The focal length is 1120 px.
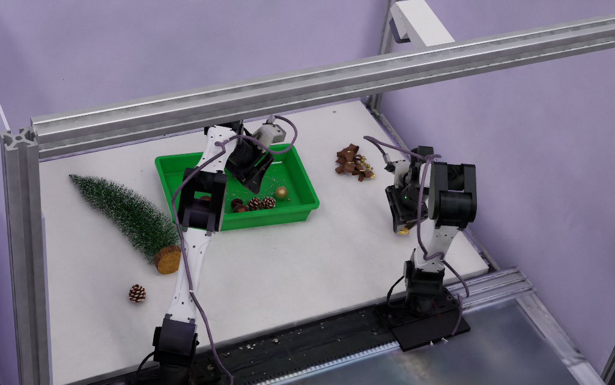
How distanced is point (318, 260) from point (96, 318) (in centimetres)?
55.7

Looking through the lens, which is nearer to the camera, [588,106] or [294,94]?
[294,94]

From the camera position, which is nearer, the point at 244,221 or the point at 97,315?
the point at 97,315

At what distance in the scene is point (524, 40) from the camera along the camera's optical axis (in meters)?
1.703

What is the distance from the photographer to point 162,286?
8.510 ft

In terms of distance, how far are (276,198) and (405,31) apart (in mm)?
1180

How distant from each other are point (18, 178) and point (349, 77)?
47.5 centimetres

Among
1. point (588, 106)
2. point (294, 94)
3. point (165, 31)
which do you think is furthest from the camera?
point (165, 31)

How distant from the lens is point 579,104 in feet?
7.988

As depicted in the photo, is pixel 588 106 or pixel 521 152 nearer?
pixel 588 106

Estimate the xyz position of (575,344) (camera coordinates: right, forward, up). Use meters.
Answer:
(0.633, 2.641, -0.360)

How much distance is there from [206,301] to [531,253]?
2.624 ft

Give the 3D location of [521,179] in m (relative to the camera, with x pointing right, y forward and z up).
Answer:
(0.515, 2.696, 0.031)

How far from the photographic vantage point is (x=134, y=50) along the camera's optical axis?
2782mm

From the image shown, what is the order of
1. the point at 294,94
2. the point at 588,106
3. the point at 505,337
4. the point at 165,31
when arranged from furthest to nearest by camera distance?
1. the point at 165,31
2. the point at 505,337
3. the point at 588,106
4. the point at 294,94

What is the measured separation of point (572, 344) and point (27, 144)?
1597 mm

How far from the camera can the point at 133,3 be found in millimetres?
2690

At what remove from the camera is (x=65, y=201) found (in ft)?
9.063

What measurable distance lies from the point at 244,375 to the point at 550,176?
2.753 feet

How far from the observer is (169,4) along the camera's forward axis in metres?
2.737

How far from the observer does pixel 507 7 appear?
259.8 centimetres

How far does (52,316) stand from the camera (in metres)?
2.484

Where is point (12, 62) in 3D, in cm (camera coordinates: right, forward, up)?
(-69.9, 265.1, 30.9)
